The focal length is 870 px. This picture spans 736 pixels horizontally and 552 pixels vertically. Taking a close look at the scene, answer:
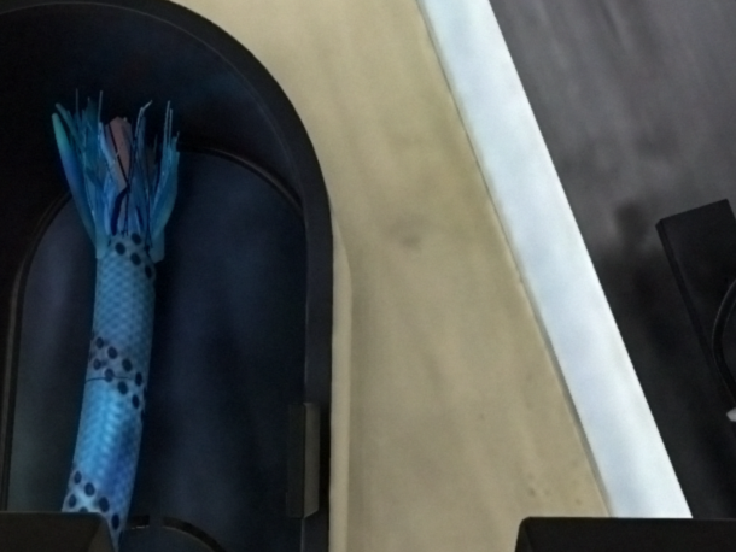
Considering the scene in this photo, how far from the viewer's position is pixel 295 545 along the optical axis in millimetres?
180

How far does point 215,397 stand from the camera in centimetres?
18.6

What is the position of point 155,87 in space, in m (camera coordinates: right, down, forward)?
(-0.043, -0.038, 0.171)

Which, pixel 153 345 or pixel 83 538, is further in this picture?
pixel 153 345

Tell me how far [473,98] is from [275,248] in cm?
8.6

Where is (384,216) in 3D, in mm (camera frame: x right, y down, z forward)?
(3, -13, 191)

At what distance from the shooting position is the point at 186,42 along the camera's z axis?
144mm

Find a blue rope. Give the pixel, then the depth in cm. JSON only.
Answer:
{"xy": [126, 242], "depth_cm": 17.8}

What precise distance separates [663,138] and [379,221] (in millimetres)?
925

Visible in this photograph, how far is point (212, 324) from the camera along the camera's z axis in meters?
0.189

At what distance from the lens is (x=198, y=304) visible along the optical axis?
190mm

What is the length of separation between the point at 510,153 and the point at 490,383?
8.2 cm

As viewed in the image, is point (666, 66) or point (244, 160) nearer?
point (244, 160)

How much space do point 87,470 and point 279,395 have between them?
0.042 m

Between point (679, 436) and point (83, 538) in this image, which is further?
point (679, 436)

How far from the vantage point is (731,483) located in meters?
0.970

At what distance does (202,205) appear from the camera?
193 mm

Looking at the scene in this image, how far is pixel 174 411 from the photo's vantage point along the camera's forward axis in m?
0.187
